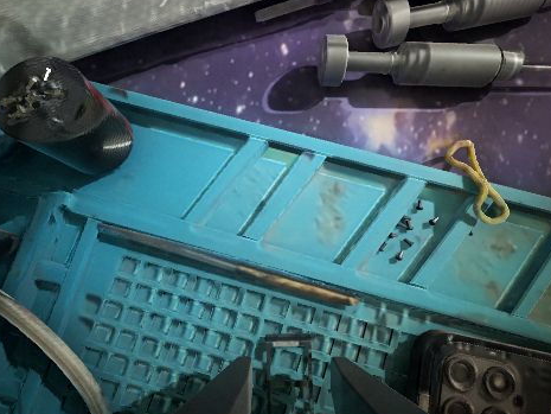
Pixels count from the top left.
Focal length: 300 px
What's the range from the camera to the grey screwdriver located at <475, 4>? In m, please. 0.115 m.
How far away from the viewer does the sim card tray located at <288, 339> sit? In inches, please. Somewhere near 3.9 in.
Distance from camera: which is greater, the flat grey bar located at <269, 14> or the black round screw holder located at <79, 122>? It would be the flat grey bar.
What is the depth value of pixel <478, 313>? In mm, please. Roughly 100 mm.
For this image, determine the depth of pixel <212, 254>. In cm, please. Maybe 10.1 cm.
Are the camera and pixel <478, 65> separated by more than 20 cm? nope
